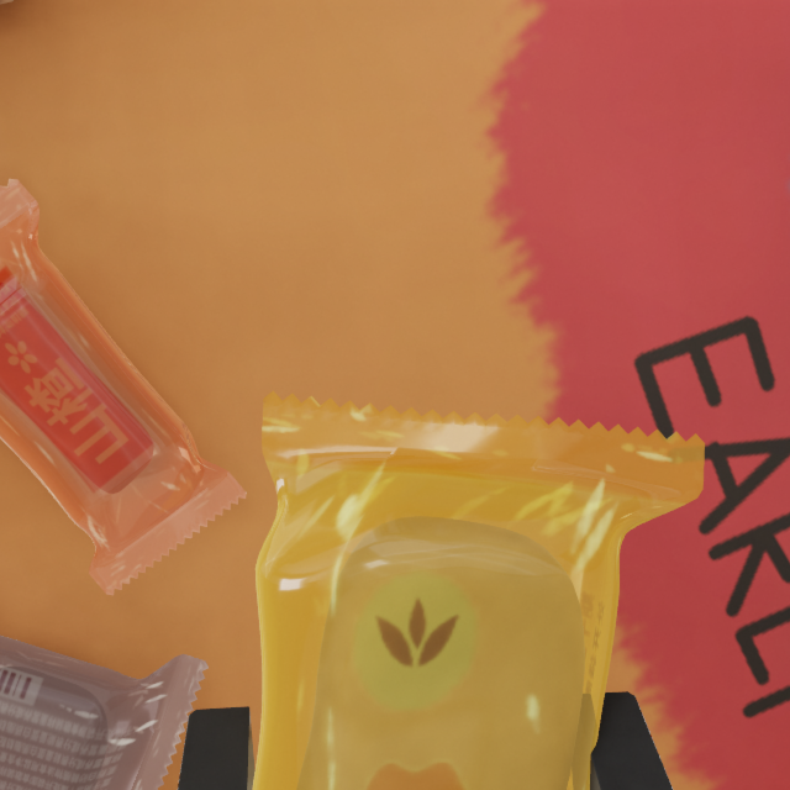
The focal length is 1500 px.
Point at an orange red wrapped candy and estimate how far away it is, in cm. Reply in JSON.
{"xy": [149, 472], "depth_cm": 28.7}
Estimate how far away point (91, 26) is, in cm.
29.3
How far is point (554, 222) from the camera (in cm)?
30.3
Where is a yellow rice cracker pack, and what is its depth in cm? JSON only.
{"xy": [474, 536], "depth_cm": 16.4}
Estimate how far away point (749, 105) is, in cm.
30.0
